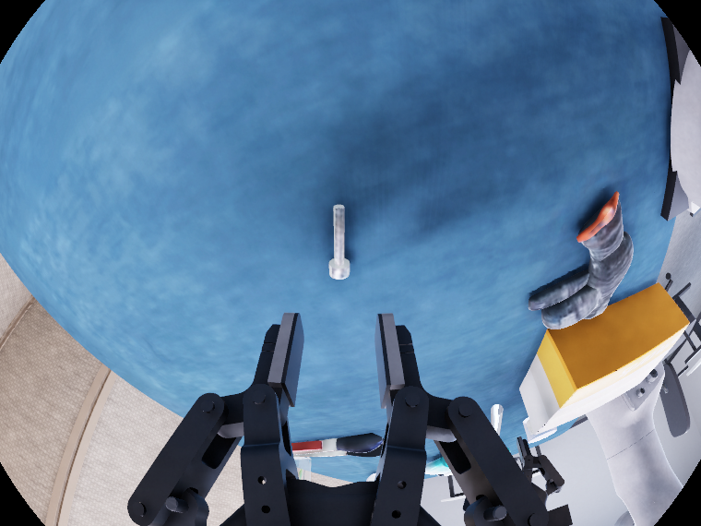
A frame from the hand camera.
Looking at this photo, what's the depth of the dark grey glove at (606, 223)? Maybe 12.2 cm.
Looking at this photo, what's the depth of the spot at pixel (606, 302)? Maybe 16.2 cm.
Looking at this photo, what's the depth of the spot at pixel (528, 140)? Maybe 11.6 cm.
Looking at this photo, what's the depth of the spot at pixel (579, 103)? Maybe 9.8 cm.
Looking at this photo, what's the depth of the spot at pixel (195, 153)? Maybe 12.1 cm.
